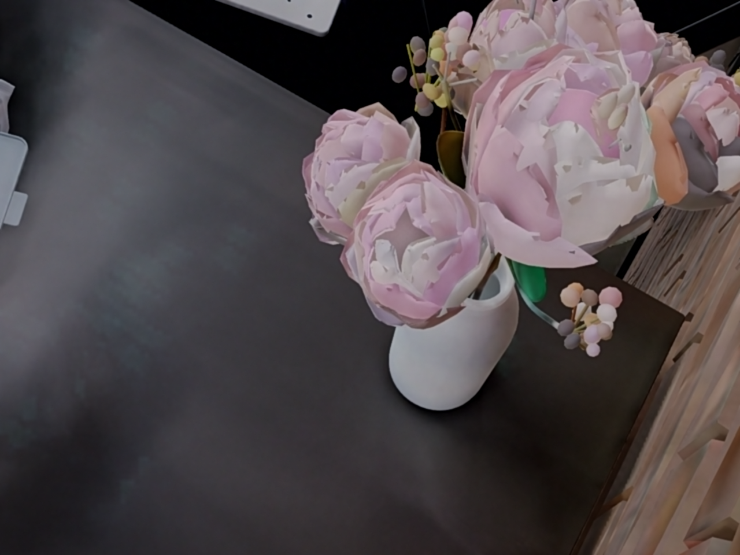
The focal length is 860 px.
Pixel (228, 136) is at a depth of 0.617 m.
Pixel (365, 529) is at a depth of 0.498 m.
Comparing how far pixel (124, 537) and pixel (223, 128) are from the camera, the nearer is pixel (124, 537).
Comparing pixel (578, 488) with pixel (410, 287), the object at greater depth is pixel (578, 488).
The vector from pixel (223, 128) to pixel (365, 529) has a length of 0.301 m.
